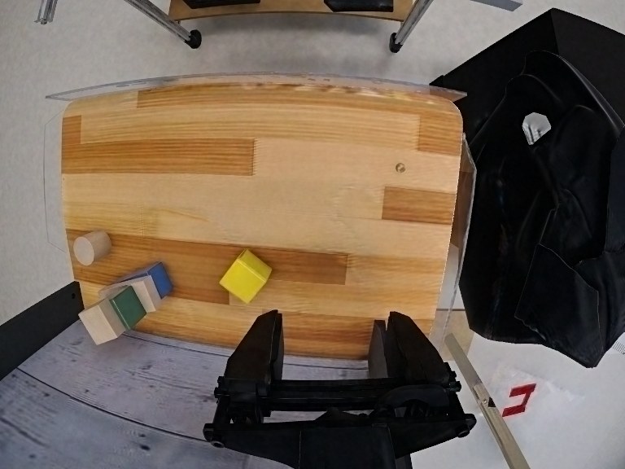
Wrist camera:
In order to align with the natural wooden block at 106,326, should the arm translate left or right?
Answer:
left
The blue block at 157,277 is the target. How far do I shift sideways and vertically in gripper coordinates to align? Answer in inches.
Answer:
left by 6.0 inches; down by 1.3 inches
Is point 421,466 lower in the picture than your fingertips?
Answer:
yep
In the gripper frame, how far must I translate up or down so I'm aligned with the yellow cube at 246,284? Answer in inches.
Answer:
down by 1.2 inches
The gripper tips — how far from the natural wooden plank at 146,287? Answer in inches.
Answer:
roughly 6.9 inches
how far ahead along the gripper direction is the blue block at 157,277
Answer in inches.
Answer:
roughly 4.2 inches
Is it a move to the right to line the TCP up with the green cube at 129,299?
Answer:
nope
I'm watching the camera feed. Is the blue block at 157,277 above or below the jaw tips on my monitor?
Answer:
above
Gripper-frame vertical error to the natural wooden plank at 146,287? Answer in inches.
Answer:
down by 1.2 inches
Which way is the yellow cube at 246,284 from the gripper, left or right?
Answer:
left
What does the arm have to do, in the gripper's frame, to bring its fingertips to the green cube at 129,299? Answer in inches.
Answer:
left by 6.5 inches; down by 1.4 inches; forward by 2.7 inches
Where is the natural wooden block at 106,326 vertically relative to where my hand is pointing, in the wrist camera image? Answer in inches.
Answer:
down by 1.5 inches
